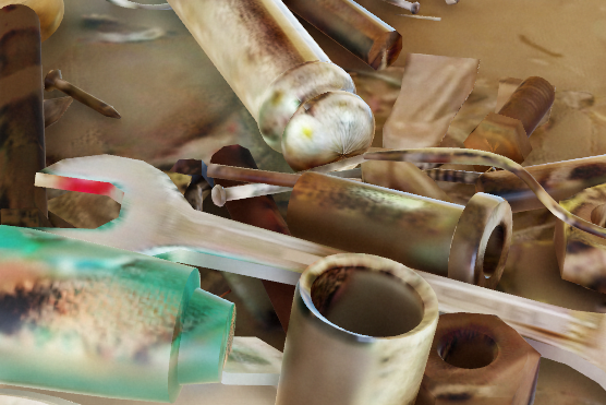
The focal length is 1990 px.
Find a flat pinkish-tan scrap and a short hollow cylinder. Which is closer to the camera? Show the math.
Flat pinkish-tan scrap: at (423, 84), depth ≈ 52.2 cm
Short hollow cylinder: at (335, 317), depth ≈ 41.1 cm
Depths: 41.1 < 52.2
Closer: short hollow cylinder
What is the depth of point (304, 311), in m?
0.389
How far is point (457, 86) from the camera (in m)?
0.522
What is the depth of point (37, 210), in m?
0.440
